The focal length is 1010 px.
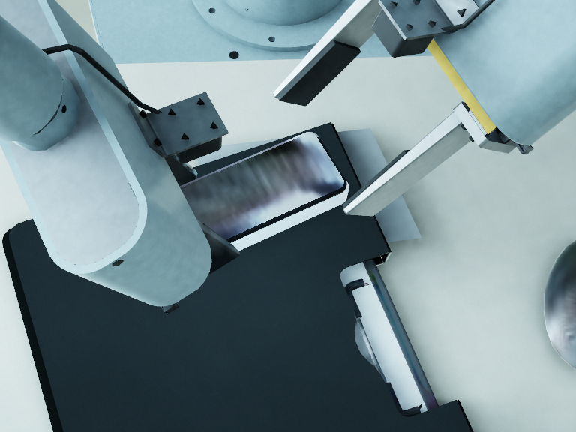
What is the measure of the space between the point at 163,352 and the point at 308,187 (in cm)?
14.4

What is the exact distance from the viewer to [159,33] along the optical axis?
1.276 m

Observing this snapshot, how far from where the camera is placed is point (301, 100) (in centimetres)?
63.1

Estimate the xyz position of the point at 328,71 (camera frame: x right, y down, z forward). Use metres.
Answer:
(0.024, -0.088, 0.617)

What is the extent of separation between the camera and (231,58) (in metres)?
1.264

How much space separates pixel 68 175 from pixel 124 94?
0.090 m

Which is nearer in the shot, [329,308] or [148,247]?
[148,247]

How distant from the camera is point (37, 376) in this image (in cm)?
65.8

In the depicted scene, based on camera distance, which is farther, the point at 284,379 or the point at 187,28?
the point at 187,28

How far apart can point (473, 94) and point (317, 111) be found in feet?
0.787

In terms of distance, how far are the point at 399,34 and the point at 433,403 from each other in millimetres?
253

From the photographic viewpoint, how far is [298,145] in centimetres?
63.7

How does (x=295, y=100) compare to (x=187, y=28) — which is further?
(x=187, y=28)

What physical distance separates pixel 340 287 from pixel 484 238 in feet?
0.382

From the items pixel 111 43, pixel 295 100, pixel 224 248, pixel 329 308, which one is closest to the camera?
pixel 224 248

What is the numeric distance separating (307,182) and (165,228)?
199mm

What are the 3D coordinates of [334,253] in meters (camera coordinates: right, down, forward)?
(0.031, 0.026, 0.686)

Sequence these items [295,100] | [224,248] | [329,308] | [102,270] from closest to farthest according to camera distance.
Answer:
1. [102,270]
2. [224,248]
3. [295,100]
4. [329,308]

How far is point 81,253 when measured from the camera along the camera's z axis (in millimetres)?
424

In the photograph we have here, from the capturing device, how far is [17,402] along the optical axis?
0.650 meters

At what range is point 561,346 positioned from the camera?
0.667 meters

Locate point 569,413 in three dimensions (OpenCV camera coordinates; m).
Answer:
(0.184, 0.129, 0.662)

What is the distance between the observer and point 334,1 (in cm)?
128.1
